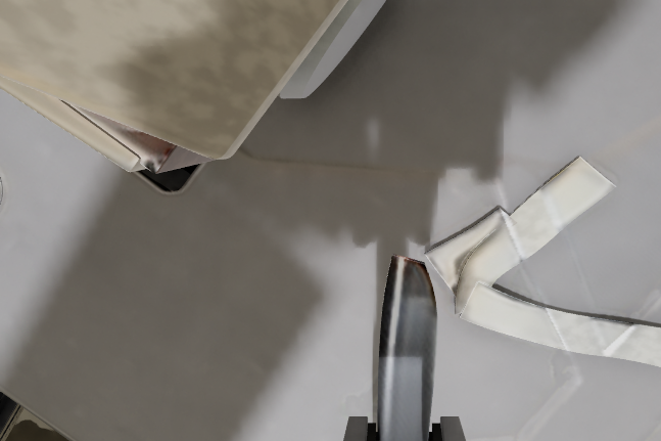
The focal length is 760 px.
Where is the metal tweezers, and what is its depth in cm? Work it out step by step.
Position in the image: (408, 433)
Edge pixels: (378, 371), (435, 374)
Span in the image = √((435 − 378)² + (374 − 371)²) = 57 px
Actual span ≈ 1.3 cm
Depth = focal length × actual span ÷ span in the image = 760 × 1.3 ÷ 57 = 17.3 cm
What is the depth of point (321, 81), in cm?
23.8
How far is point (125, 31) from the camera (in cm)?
12.9
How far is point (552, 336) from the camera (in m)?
0.281
